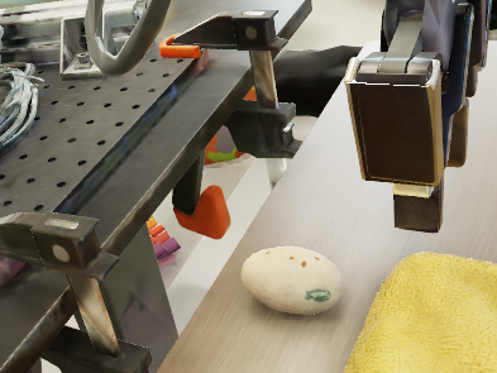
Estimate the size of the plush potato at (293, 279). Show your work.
Physical size ~ 6.0 cm
Endpoints: (241, 274), (342, 285)
Size in the image = sqrt((342 - 241)**2 + (285 - 274)**2) = 102 px
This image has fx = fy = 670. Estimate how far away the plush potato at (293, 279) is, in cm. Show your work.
Depth = focal length * physical size / size in the image = 670 * 6.0 / 102 = 39.4 cm
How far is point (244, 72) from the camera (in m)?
0.53
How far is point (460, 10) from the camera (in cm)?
26.6
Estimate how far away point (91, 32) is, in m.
0.19
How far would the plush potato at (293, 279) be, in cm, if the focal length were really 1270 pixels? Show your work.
Depth = focal length * physical size / size in the image = 1270 * 6.0 / 102 = 74.7 cm
